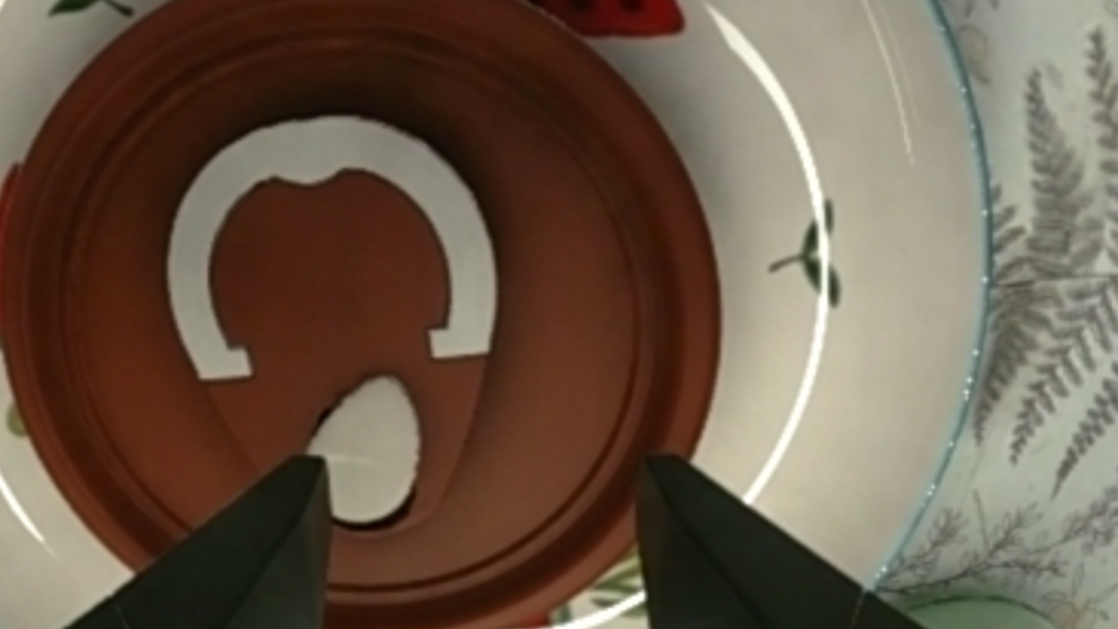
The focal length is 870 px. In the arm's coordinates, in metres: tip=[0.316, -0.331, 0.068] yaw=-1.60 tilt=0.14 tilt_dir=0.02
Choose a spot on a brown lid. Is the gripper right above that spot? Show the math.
Brown lid: at (511, 267)
Spot straight below the gripper: (481, 385)
Error right in the image: about 0.004 m
Error up in the image: about 0.019 m
Image right, in the arm's axes = (cos(yaw), sin(yaw)) = (cos(-1.60), sin(-1.60)) = (-0.029, -1.000)
Image up, in the arm's axes = (-sin(yaw), cos(yaw)) = (1.000, -0.029)
Move = error right * image right + error up * image up = 0.004 * (-0.029, -1.000) + 0.019 * (1.000, -0.029) = (0.019, -0.005) m
New position = tip + move = (0.316, -0.331) + (0.019, -0.005) = (0.335, -0.336) m
Length of the move = sqrt(0.019^2 + (-0.005)^2) = 0.01965 m
Lined up (within 0.02 m)? 0.01965 < 0.02, so yes
